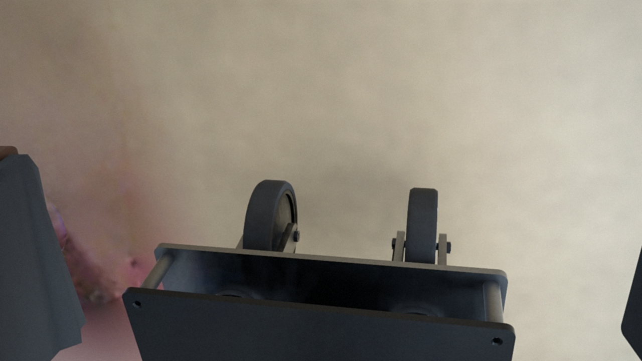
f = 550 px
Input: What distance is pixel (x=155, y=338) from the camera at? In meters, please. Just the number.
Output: 0.712
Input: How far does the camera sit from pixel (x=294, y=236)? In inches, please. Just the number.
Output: 36.5
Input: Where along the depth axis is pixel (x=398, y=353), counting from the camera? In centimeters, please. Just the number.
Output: 64.0
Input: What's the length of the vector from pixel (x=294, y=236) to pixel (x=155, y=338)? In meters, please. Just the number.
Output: 0.296
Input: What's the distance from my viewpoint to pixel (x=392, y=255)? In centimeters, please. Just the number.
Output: 87.5
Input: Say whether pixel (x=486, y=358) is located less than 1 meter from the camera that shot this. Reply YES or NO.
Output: YES
